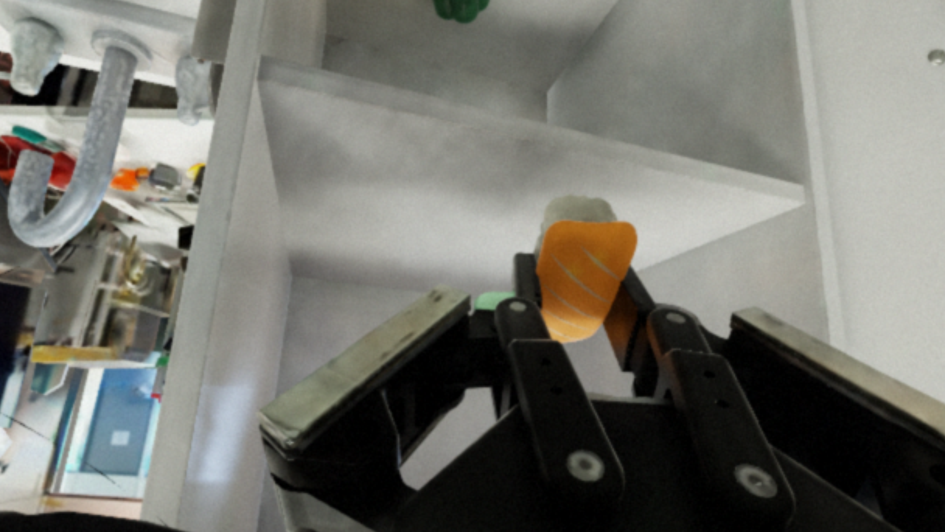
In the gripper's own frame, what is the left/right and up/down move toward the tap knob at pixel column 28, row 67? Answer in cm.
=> Left by 33.8 cm / up by 6.0 cm.
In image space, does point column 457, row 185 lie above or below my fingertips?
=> Above.
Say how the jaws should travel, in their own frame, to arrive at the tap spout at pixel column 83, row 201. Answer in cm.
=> Left by 29.9 cm / down by 1.9 cm / forward by 14.7 cm.
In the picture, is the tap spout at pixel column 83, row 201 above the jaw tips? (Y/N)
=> Y.
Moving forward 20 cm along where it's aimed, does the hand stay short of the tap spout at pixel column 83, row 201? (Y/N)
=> N.
